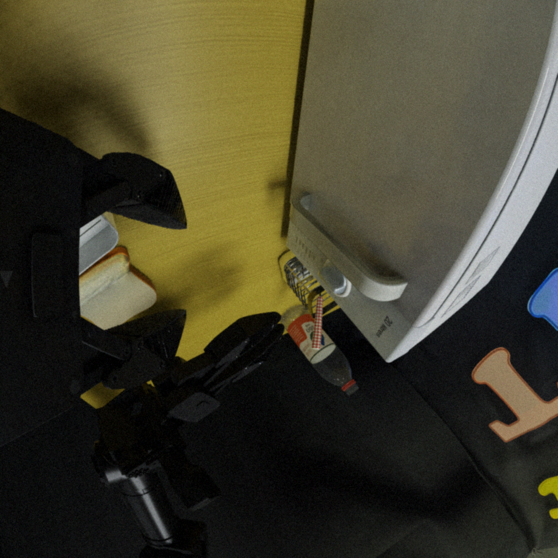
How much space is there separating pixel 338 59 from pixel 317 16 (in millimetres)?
61

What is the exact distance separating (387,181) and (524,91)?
0.458 ft

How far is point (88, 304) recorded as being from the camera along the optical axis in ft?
1.01

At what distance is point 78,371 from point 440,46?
0.855 feet

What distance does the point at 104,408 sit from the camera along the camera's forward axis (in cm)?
28.8

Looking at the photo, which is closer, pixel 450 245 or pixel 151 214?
pixel 151 214

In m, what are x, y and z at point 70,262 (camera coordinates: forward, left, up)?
(0.066, 0.060, 0.005)

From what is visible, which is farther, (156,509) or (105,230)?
(156,509)

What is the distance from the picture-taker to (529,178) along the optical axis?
0.520 feet

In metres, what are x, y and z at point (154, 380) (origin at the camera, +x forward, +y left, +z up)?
(0.286, 0.142, -0.116)

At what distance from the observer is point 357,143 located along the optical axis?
0.771 ft

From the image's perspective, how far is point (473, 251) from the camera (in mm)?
190

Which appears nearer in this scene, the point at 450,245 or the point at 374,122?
the point at 450,245

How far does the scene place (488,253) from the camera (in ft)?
0.73

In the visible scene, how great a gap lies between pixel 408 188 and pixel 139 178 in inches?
7.67

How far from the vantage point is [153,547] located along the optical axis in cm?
31.3

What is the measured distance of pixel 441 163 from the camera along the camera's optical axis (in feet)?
0.56
